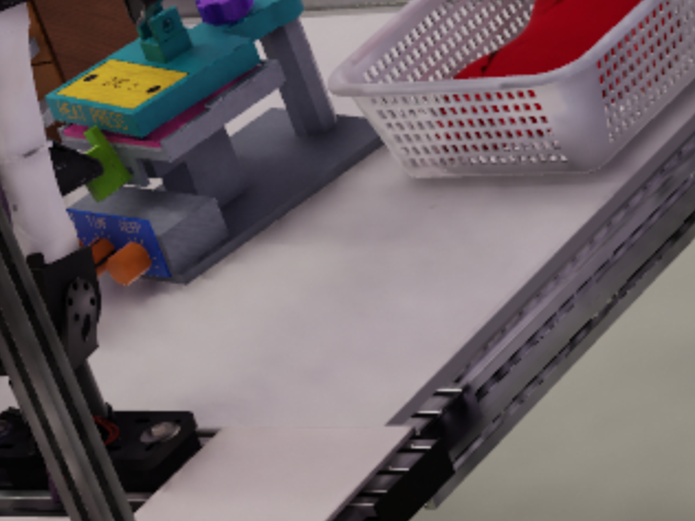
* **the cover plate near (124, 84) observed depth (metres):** 4.06
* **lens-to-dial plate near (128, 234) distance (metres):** 4.02
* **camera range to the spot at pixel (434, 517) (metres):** 5.23
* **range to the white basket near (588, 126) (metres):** 3.90
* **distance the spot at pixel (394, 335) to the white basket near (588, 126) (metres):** 0.25
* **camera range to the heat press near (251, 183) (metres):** 4.13
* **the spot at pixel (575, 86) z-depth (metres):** 3.87
